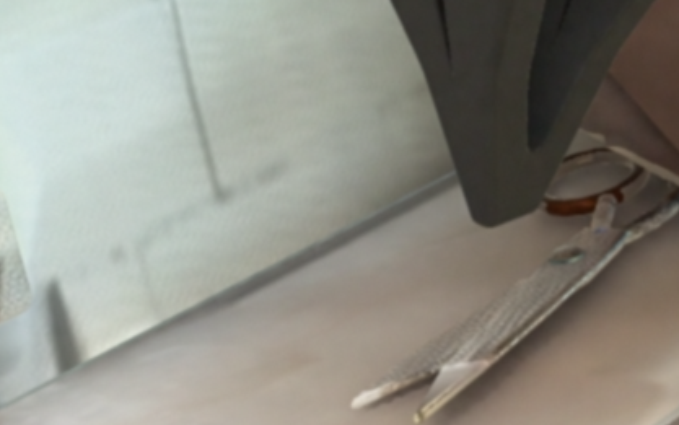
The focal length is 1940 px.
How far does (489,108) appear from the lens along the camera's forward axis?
32.9 centimetres

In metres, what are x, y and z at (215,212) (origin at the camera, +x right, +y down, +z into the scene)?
(-0.027, 0.000, 0.419)

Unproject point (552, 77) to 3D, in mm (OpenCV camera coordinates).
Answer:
(38, -24, 348)

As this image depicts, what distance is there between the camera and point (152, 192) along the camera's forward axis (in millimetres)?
406

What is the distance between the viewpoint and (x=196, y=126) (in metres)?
0.41

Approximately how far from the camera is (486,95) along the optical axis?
0.33 meters

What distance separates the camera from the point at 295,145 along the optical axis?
17.12 inches

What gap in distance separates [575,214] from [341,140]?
0.195 ft

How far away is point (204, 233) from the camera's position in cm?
41.7

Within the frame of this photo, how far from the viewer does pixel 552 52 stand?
34.8 cm

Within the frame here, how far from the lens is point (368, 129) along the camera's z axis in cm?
45.1
